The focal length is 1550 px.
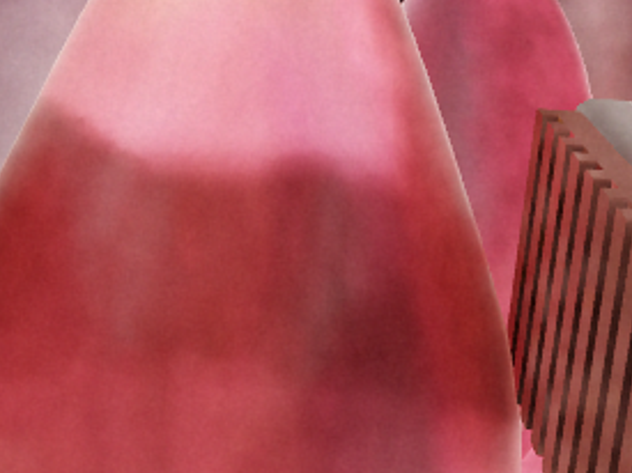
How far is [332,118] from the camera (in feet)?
0.320

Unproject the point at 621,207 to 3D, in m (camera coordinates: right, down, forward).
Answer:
(0.017, -0.002, 0.085)

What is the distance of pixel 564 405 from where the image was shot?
0.306 ft

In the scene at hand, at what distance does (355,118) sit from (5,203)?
0.077 feet

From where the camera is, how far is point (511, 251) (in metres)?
0.211

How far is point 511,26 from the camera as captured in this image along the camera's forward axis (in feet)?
0.731

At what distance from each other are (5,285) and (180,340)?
0.013m

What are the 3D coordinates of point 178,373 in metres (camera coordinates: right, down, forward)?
(-0.008, 0.008, 0.091)

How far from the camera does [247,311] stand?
0.092 metres

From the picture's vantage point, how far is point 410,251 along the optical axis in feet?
0.320

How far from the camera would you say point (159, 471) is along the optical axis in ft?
0.296

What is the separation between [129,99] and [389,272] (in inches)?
0.77

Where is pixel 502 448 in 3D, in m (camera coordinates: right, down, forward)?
(0.012, 0.014, 0.101)

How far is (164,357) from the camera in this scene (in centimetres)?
9.2

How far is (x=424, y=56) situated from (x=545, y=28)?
0.70 inches

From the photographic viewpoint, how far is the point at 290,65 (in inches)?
3.84
